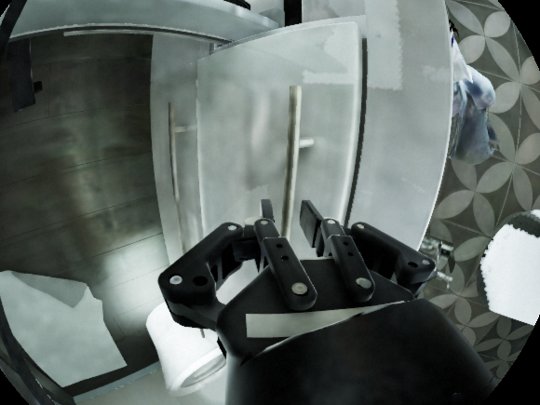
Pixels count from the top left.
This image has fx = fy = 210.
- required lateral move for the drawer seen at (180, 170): Left
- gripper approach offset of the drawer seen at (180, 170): 9 inches
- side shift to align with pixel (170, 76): Left 7 inches
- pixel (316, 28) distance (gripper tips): 6 inches
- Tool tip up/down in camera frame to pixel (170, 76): Up
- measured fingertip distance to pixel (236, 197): 5 inches
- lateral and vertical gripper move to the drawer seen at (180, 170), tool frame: Left 6 inches, down 1 inch
